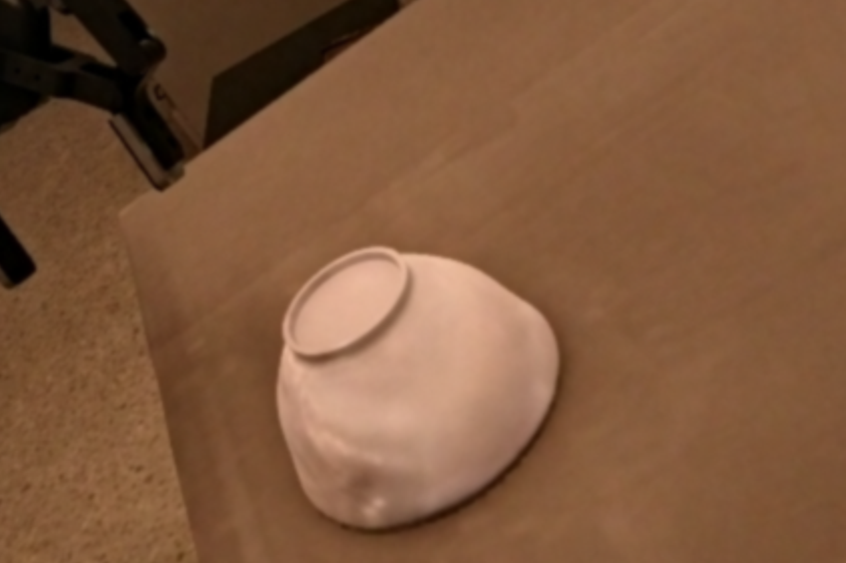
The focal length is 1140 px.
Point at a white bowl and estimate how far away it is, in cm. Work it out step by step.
Pixel: (409, 369)
Edge pixels: (390, 526), (436, 256)
Span in the image = √((436 − 390)² + (526 − 256)²) = 274 px
True span ≈ 11.2 cm
Depth = focal length × true span ÷ span in the image = 1140 × 11.2 ÷ 274 = 46.6 cm
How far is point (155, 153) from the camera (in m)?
0.49
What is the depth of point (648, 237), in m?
0.51
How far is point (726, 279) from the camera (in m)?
0.47
